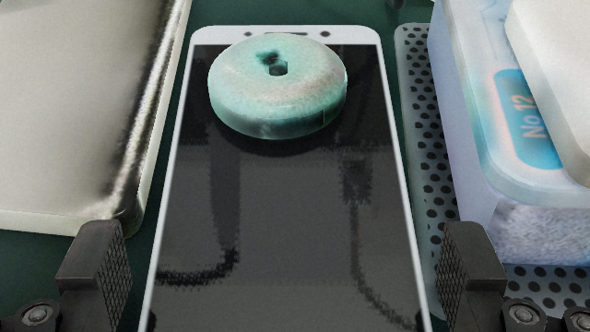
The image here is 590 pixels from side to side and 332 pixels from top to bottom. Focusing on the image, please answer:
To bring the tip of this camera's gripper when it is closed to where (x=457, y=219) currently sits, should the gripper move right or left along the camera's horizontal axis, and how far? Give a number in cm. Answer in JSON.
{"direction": "right", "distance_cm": 4.7}

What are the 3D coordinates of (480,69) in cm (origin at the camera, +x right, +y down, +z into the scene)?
(4.9, -2.5, 15.0)

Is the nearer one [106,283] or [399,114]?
[106,283]

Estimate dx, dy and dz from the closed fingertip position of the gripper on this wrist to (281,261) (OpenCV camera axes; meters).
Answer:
(-0.001, 0.003, 0.015)

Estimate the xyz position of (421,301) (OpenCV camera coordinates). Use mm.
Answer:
(30, 31, 132)

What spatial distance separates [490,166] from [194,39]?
0.117 m

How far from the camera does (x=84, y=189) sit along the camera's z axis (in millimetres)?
152

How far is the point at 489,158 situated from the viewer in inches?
5.10

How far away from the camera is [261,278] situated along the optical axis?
0.448 feet

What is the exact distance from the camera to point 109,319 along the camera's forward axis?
11.4 centimetres

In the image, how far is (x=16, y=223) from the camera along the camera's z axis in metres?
0.153

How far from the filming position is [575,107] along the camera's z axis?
0.415ft

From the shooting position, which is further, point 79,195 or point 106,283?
point 79,195

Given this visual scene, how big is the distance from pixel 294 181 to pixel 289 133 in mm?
16

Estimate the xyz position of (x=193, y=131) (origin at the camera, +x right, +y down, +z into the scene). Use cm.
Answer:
(-3.1, -1.0, 17.0)

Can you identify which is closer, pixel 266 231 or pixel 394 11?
pixel 266 231

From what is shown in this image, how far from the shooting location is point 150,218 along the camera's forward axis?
160 millimetres

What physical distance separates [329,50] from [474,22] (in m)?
0.044

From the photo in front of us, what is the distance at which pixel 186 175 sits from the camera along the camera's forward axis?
0.158 meters

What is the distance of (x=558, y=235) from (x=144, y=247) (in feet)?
0.345

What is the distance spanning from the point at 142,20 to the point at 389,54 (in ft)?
0.298

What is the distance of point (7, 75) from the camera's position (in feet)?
0.606

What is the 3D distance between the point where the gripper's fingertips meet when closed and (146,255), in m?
0.046

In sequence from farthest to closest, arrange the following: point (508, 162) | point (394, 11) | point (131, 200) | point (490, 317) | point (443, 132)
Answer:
point (394, 11), point (443, 132), point (131, 200), point (508, 162), point (490, 317)

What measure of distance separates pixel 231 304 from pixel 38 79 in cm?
10.4

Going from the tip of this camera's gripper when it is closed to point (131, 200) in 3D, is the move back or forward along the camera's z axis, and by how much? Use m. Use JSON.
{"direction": "forward", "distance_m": 0.026}

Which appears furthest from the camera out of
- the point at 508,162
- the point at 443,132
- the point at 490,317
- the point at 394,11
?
the point at 394,11
